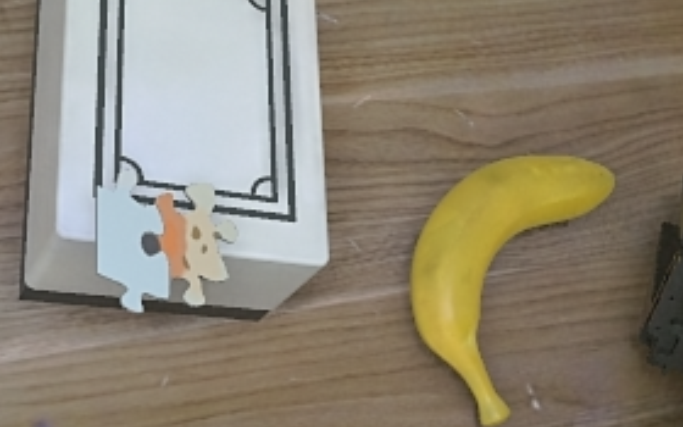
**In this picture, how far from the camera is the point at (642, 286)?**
around 70.0 cm

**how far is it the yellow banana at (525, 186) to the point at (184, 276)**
around 22.5 cm

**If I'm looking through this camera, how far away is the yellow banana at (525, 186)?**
around 64.7 cm

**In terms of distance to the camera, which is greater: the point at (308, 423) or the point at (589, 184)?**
the point at (589, 184)

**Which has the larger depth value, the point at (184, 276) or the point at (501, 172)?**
the point at (501, 172)

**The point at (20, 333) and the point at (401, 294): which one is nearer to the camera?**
the point at (20, 333)

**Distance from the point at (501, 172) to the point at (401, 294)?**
around 8.3 cm

